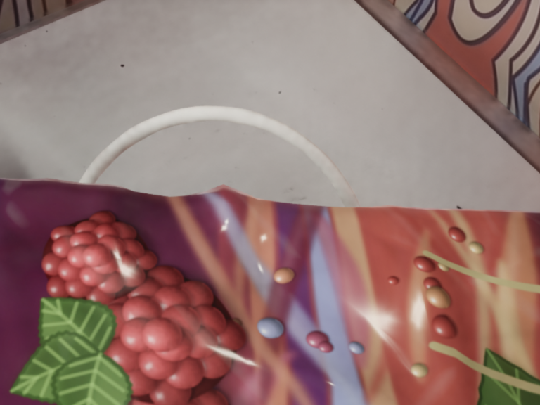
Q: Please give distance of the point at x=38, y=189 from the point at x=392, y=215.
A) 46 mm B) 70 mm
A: A
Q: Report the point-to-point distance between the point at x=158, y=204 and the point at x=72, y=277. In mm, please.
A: 16 mm
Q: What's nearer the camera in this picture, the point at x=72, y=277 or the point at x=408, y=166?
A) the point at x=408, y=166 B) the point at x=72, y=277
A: B
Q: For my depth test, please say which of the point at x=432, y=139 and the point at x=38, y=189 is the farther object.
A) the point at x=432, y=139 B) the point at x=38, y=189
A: A
